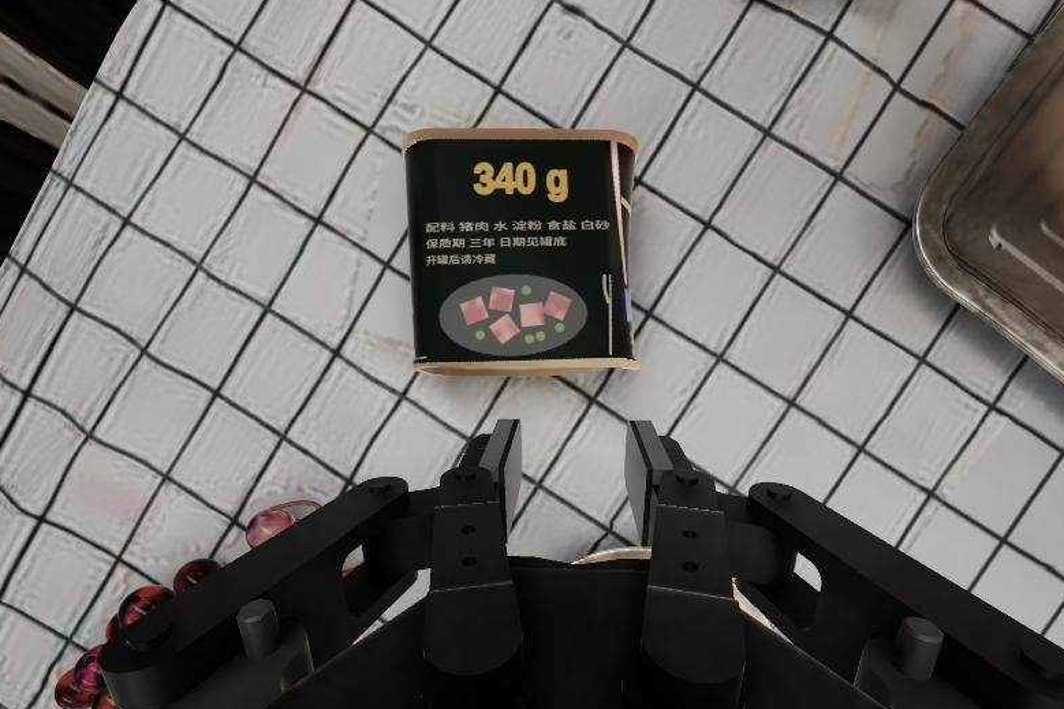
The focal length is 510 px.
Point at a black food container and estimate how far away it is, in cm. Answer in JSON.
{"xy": [495, 245], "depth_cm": 18.8}
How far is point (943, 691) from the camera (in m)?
0.071
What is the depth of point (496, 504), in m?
0.096
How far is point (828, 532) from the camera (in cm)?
9.5
